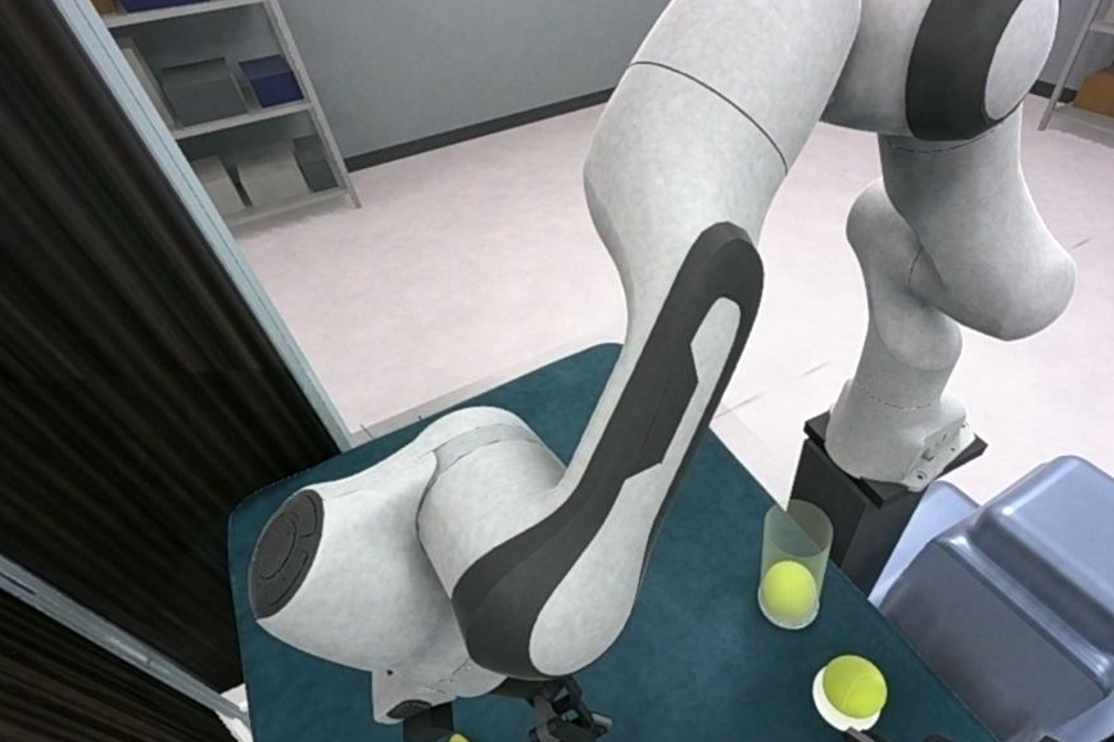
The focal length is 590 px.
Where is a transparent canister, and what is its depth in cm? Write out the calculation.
Position in the image: (798, 580)
Endpoints: (762, 561), (826, 566)
Apparent size = sqrt((826 - 762)^2 + (566 - 561)^2) = 64 px
Real size ≈ 6.8 cm
Distance from the camera = focal length * real size / apparent size = 590 * 6.8 / 64 = 62.7 cm
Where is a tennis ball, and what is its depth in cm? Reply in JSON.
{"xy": [864, 695], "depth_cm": 60.5}
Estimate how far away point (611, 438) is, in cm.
27.7
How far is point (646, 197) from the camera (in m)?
0.293
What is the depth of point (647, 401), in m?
0.277
